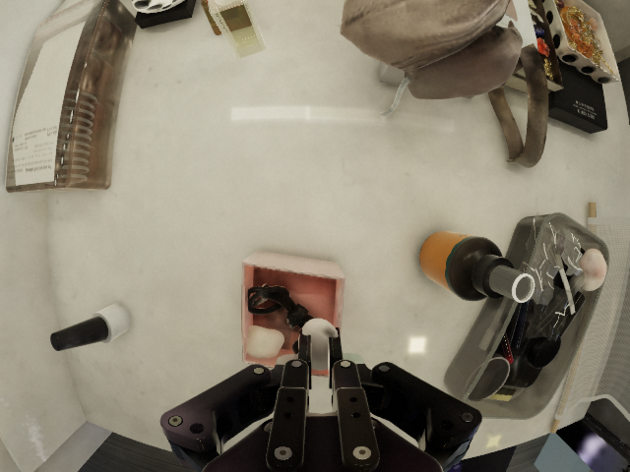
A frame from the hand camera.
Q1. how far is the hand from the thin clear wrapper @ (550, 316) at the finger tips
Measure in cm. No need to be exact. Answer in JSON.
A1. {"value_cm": 25}

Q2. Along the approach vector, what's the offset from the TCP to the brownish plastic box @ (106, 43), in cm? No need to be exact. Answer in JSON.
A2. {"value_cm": 6}

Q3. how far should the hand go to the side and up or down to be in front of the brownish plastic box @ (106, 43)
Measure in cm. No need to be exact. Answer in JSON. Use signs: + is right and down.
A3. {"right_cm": -21, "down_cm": -25}

